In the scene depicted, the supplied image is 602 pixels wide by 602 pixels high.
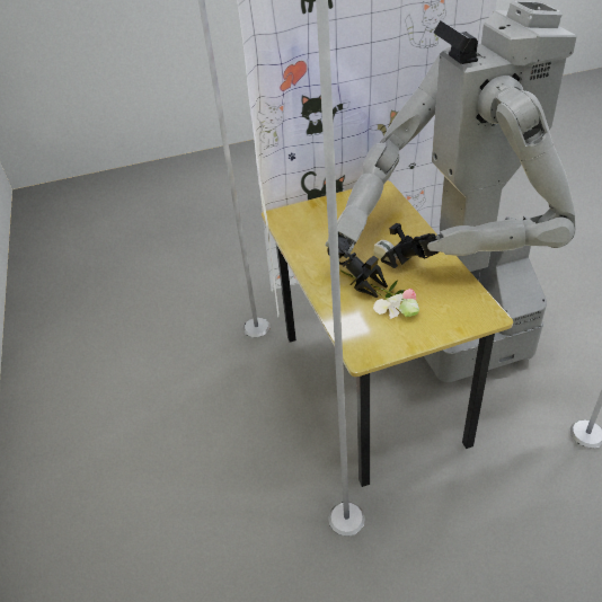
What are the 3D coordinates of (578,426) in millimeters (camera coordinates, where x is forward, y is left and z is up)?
(2565, -1161, -525)

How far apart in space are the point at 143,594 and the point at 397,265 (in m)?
1.479

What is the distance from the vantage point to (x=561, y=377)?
279.6 cm

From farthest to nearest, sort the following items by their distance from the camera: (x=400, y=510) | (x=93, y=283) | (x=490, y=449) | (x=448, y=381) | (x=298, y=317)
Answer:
(x=93, y=283) → (x=298, y=317) → (x=448, y=381) → (x=490, y=449) → (x=400, y=510)

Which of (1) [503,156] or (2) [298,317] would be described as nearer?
(1) [503,156]

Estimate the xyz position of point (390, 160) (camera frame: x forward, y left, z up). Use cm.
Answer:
(230.4, -33.5, 52.5)

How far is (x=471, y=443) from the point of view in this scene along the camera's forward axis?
254.2cm

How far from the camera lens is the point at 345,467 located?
211.2 cm

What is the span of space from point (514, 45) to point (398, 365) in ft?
4.924

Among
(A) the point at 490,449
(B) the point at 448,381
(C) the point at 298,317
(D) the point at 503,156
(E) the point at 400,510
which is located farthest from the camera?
(C) the point at 298,317

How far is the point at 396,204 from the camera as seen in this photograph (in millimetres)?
2609

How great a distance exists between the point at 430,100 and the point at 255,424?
1.520 metres

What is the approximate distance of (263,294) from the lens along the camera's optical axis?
336.7 cm

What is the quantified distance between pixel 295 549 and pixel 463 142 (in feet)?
5.201

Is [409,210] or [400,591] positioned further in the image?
[409,210]

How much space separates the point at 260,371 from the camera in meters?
2.960

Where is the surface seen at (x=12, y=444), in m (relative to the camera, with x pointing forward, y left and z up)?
(2.755, 1.254, -0.626)

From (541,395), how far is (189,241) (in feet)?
7.132

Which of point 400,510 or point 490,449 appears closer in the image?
point 400,510

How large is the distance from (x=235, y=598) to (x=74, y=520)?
2.390 ft

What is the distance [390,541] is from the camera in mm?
2294

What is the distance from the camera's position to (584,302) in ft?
10.298

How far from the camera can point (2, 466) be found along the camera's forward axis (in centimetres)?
267.6
